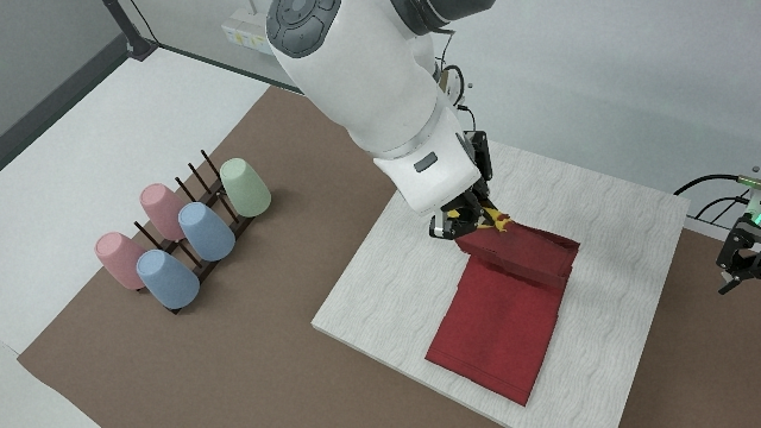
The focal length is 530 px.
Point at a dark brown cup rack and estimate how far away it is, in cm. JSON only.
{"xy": [217, 188], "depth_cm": 113.2}
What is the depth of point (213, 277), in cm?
103.2
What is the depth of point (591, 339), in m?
0.74
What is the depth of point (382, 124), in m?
0.42
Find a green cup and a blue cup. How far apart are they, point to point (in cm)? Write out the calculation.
Green cup: pixel (244, 182), depth ~ 100.4 cm
Blue cup: pixel (190, 218), depth ~ 95.4 cm
Offset across the image ~ 10.8 cm
Depth offset = 100.4 - 95.4 = 5.0 cm
Distance = sqrt(offset across the image**2 + depth offset**2) = sqrt(10.8**2 + 5.0**2) = 11.9 cm
